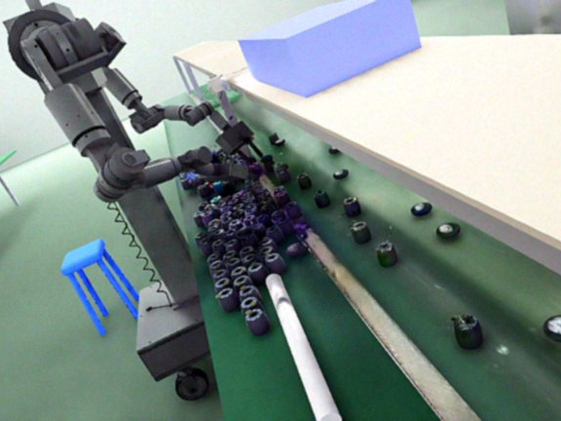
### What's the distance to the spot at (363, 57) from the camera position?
Its depth is about 105 cm.

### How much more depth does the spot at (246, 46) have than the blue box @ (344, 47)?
Around 40 cm, I think.

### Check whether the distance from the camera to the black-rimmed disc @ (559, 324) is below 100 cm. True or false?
True.

